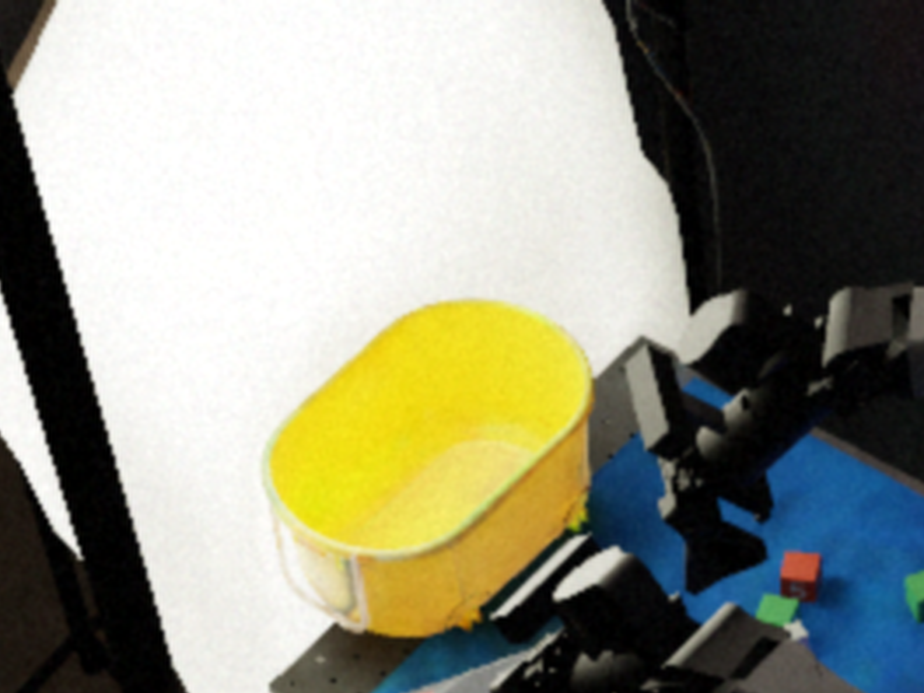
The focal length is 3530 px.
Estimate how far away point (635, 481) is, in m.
3.058
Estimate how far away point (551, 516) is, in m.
2.979
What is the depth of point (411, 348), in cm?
305.1
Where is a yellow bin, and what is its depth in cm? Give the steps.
Pixel: (432, 519)
Edges: (343, 367), (524, 563)
Size in pixels = √((524 − 343)² + (563 − 367)²) = 267 px
Physical size ≈ 22.9 cm
Depth = focal length × physical size ÷ size in pixels = 3530 × 22.9 ÷ 267 = 302.8 cm
